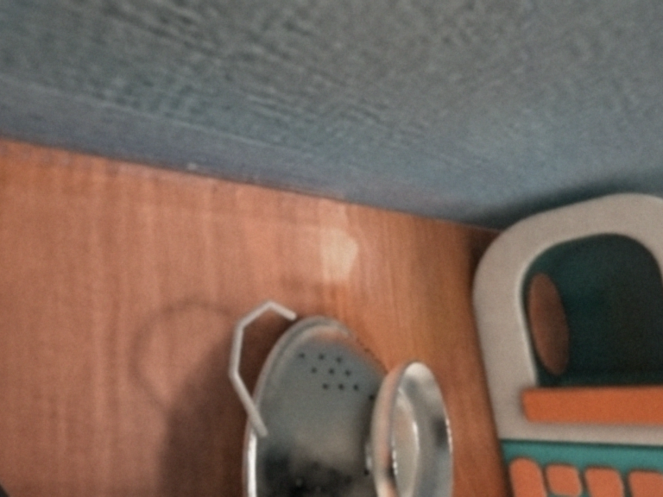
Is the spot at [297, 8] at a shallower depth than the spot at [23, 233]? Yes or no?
yes
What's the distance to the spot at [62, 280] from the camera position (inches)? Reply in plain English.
About 5 inches from the camera.
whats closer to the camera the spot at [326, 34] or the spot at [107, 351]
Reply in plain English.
That would be the spot at [326, 34].
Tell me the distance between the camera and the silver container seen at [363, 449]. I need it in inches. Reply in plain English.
It's 6 inches away.
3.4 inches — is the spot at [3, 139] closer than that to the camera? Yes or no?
no
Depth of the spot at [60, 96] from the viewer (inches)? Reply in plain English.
It's roughly 5 inches from the lens.
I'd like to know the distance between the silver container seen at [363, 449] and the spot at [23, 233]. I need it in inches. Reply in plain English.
Approximately 5 inches.
